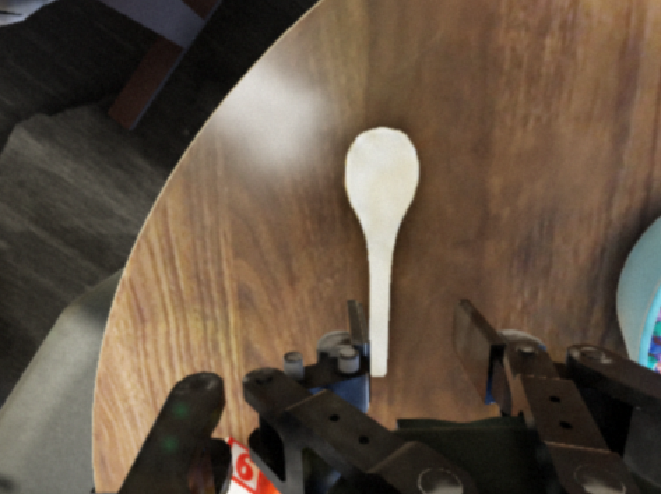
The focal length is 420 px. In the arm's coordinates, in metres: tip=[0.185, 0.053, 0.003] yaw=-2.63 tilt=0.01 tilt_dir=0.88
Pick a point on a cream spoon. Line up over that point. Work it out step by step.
Cream spoon: pixel (372, 200)
Where the gripper would land: (381, 274)
Gap right in the picture ≈ -0.004 m
Gap up in the picture ≈ 0.041 m
Picture right, in the arm's axes = (cos(yaw), sin(yaw)) = (cos(-2.63), sin(-2.63)) = (-0.872, -0.490)
Picture up, in the arm's axes = (-sin(yaw), cos(yaw)) = (0.490, -0.872)
Move = gap right × picture right + gap up × picture up = -0.004 × (-0.872, -0.490) + 0.041 × (0.490, -0.872) = (0.024, -0.034) m
Goal = tip + move = (0.185, 0.053) + (0.024, -0.034) = (0.209, 0.019) m
Distance to move = √(0.024² + (-0.034)²) = 0.042 m
Already lined up (within 0.02 m)? 0.042 ≥ 0.02, so no
